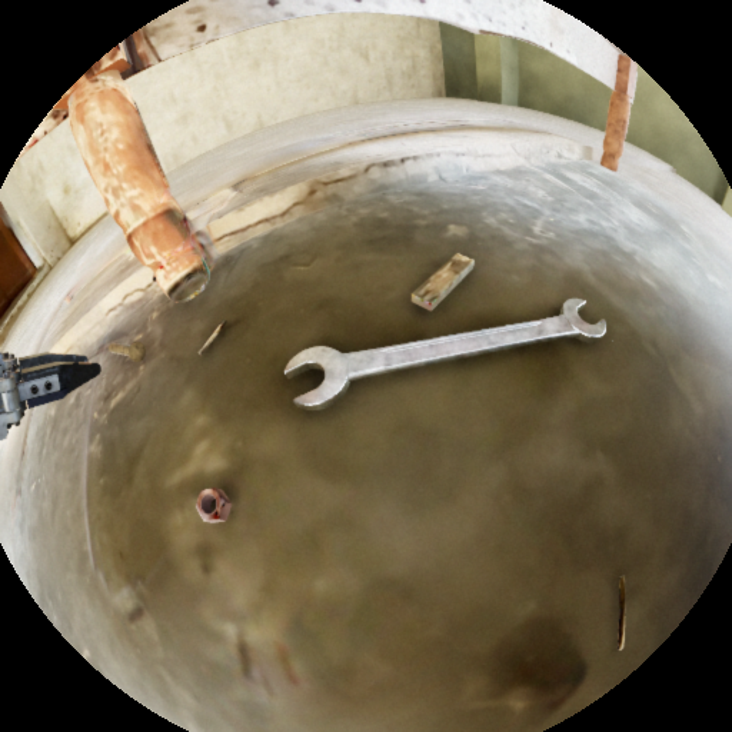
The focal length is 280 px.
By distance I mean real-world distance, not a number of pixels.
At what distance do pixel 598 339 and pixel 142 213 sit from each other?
12.81 inches

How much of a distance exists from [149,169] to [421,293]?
22.0 centimetres

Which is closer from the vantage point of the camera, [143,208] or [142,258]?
[143,208]

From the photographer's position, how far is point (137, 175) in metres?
0.12

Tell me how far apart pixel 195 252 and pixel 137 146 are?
0.366 feet

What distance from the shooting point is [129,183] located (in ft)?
0.39

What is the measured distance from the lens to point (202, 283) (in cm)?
21.7

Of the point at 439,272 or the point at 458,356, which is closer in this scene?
the point at 458,356

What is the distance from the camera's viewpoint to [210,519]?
0.10m

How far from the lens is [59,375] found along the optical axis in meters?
0.09

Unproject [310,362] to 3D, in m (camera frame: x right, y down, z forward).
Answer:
(-0.029, -0.002, 0.146)

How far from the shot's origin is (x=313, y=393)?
13.4cm

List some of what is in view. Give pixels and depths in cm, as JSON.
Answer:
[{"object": "silver open end wrench", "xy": [542, 329], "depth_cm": 13.9}, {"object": "brown wooden block", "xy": [452, 270], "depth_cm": 17.2}]

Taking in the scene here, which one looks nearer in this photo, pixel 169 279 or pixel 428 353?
pixel 428 353

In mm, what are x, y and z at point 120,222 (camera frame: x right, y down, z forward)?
(-189, -110, 136)

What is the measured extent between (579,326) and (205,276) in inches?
11.62

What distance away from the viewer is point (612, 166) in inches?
14.23

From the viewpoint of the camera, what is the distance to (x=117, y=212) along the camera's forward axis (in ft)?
0.42
